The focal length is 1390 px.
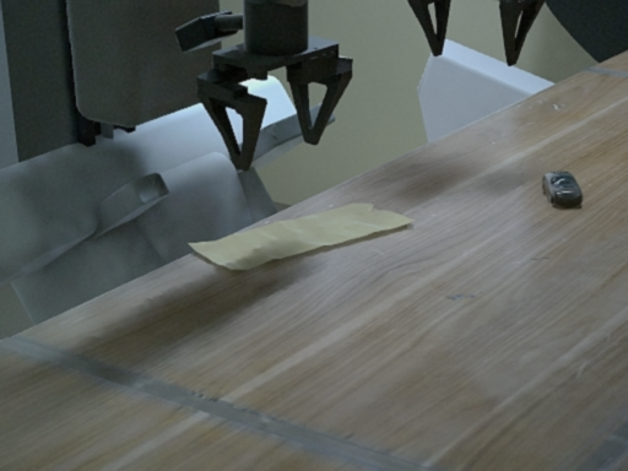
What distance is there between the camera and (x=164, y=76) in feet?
4.966

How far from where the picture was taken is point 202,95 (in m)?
1.204

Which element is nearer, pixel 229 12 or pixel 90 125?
pixel 229 12

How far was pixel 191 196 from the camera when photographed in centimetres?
166.9

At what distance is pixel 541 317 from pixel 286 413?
258 mm

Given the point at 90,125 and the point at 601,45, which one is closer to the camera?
the point at 90,125

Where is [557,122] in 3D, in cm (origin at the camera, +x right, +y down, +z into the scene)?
(29.2, -13.6, 166.6)

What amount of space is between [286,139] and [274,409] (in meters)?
0.771

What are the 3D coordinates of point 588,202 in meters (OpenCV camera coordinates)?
(0.274, -0.033, 1.393)

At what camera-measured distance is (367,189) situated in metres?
1.452

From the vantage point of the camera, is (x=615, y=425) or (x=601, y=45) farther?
(x=601, y=45)

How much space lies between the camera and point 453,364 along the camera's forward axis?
1.058 m

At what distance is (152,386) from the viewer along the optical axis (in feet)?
3.404

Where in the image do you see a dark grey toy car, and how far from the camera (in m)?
(559,185), 1.395 m

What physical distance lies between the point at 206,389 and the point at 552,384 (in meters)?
0.255

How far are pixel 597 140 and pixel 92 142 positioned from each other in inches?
22.85

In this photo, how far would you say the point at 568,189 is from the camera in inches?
54.52

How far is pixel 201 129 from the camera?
1.739 metres
